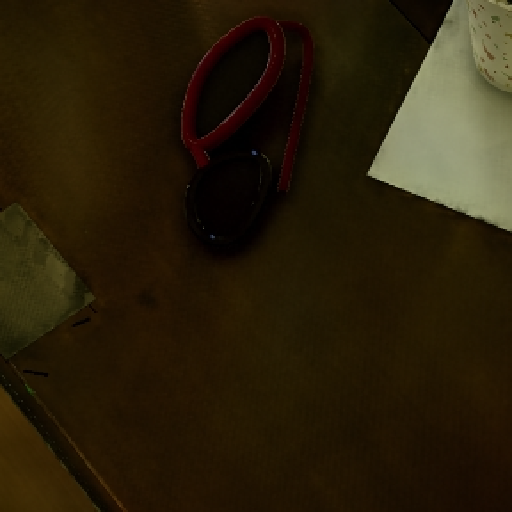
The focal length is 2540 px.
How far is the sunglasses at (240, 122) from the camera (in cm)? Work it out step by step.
True span ≈ 14.2 cm
Edges: (216, 246), (262, 16)
Span in pixels = √((262 − 216)² + (246 − 16)²) = 235 px
Distance = focal length × true span / span in pixels = 2540 × 14.2 / 235 = 153.5 cm
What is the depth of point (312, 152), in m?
1.479
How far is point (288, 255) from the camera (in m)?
1.448
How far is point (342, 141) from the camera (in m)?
1.482
